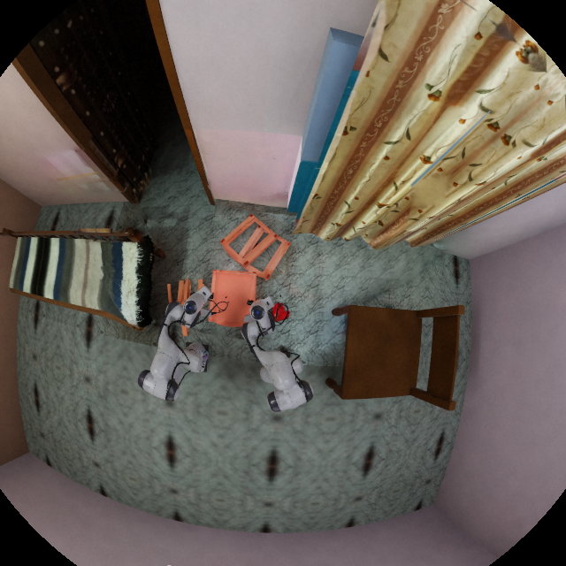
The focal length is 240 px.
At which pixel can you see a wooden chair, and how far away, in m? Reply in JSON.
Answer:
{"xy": [378, 344], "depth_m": 1.400}

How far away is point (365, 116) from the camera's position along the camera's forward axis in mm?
648

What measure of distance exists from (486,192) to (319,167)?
95.1 cm

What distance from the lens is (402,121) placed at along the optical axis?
0.615 meters

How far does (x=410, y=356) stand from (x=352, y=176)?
1190 mm

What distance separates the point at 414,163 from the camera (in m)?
0.827

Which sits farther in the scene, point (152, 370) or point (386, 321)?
point (386, 321)

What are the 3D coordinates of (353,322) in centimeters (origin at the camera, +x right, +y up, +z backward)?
(42.7, -23.9, -140.8)

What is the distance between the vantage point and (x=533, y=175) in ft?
2.021

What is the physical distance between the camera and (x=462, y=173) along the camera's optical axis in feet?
2.549

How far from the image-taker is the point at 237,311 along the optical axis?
1523 millimetres

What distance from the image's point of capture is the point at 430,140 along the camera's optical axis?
0.679 meters

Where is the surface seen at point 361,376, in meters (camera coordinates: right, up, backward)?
(0.482, -0.575, -1.357)

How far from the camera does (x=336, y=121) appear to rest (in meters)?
0.688

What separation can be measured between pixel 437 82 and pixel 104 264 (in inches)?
75.32

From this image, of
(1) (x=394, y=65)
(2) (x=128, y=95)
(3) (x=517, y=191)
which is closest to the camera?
(1) (x=394, y=65)

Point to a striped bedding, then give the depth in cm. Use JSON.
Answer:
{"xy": [66, 267], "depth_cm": 127.0}

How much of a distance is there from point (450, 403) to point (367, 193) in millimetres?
1206

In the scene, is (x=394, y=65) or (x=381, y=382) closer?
(x=394, y=65)
